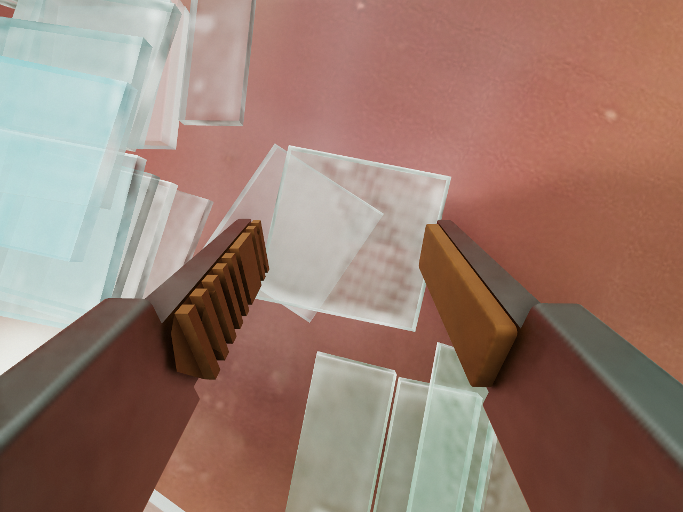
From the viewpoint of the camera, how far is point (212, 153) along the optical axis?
3.94 inches

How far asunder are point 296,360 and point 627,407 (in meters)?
0.09

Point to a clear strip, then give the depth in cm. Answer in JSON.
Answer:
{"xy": [217, 87], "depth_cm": 9.6}

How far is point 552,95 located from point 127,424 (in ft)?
0.50

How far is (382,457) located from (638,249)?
0.418ft

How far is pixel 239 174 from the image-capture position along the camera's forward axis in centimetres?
10.0

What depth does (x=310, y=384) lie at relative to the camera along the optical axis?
0.10 m

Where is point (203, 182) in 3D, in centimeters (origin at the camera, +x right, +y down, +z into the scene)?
(-5.5, -2.9, 10.0)

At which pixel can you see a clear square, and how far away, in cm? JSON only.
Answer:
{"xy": [366, 265], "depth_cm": 7.6}

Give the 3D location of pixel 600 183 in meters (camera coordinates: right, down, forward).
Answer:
(0.100, -0.028, 0.098)

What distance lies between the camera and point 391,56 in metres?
0.10

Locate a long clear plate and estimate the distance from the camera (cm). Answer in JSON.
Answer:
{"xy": [338, 395], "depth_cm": 9.3}

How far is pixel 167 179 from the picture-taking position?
100mm

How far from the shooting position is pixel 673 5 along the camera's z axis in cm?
9.8

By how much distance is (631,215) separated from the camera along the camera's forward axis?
9.7cm

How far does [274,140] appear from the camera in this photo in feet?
0.33

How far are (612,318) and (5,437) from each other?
0.15 meters
